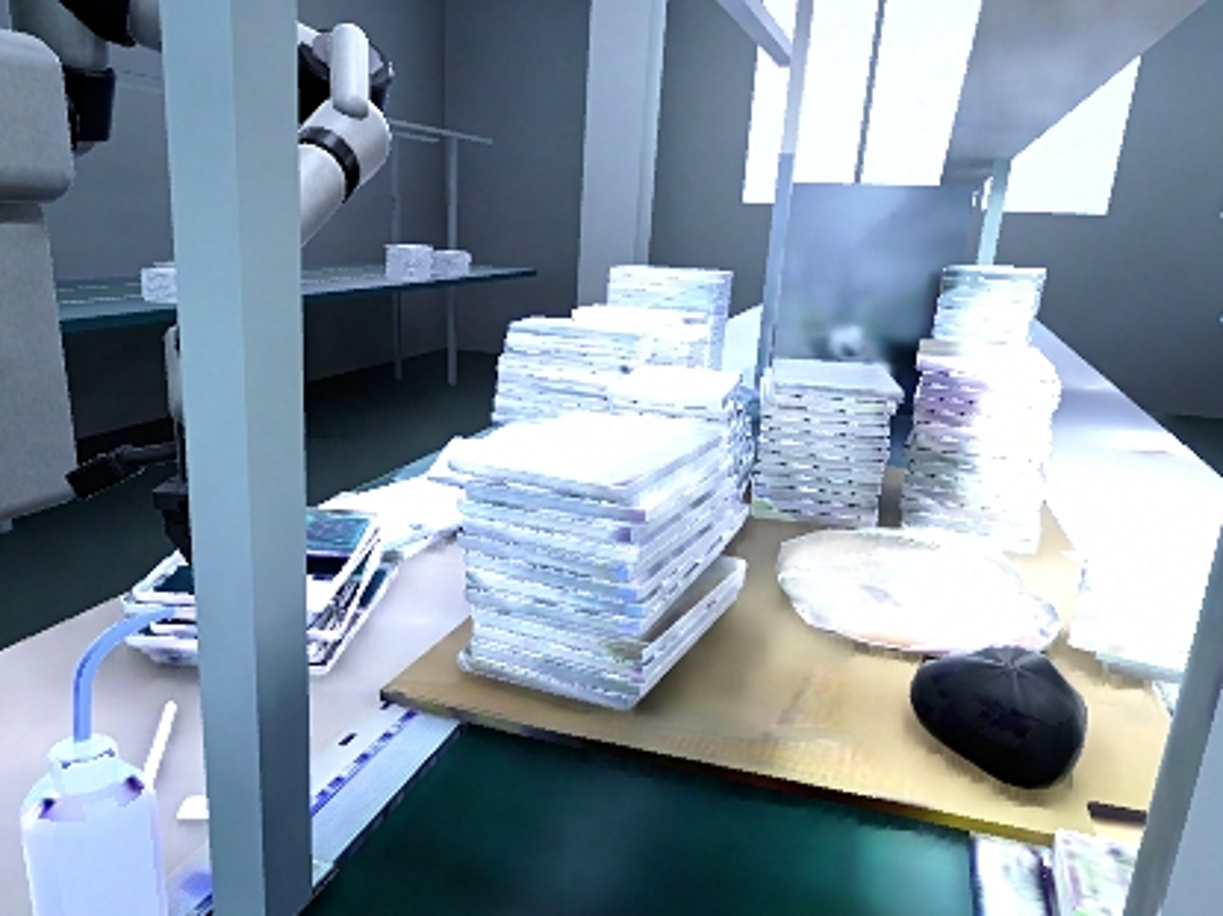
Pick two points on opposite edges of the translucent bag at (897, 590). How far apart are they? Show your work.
Actual size ≈ 25.6 cm
Edge pixels: (778, 581), (1048, 602)
Apparent size = sqrt((1048 - 778)^2 + (602 - 581)^2) = 271 px
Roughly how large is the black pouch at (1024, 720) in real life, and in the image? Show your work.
Actual size ≈ 12.4 cm
Edge pixels: (933, 659), (1078, 756)
Apparent size = sqrt((1078 - 933)^2 + (756 - 659)^2) = 174 px
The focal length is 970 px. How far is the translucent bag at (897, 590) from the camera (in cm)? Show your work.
Depth = focal length * actual size / apparent size = 970 * 25.6 / 271 = 91.6 cm
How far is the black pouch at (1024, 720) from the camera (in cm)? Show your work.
Depth = focal length * actual size / apparent size = 970 * 12.4 / 174 = 69.1 cm
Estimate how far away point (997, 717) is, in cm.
66.4
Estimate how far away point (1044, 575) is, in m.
1.082
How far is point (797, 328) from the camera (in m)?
2.060
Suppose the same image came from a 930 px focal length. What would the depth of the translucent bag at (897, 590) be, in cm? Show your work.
Depth = focal length * actual size / apparent size = 930 * 25.6 / 271 = 87.9 cm
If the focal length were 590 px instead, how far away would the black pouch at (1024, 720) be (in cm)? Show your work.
Depth = focal length * actual size / apparent size = 590 * 12.4 / 174 = 42.0 cm
